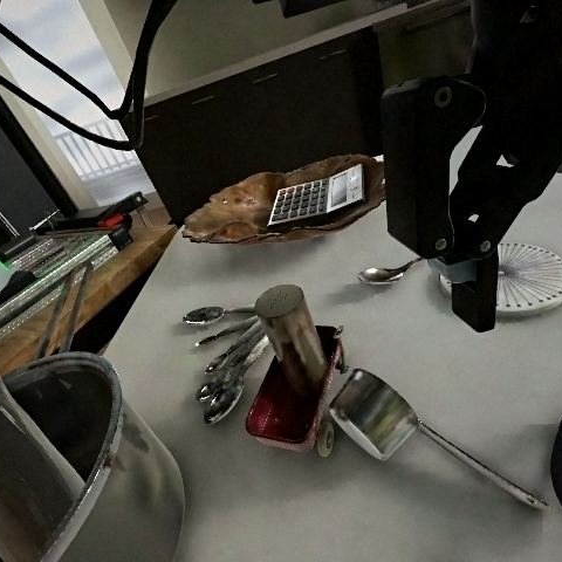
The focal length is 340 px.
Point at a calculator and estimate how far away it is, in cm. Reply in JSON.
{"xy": [301, 211], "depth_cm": 48.6}
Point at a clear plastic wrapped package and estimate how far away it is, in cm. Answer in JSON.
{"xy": [18, 509], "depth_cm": 18.6}
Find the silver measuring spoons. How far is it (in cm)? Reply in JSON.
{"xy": [224, 402], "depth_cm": 30.2}
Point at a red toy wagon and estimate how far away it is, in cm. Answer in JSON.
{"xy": [269, 419], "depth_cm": 24.6}
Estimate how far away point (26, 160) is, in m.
0.667
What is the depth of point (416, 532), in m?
0.192
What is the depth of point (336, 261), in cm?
42.6
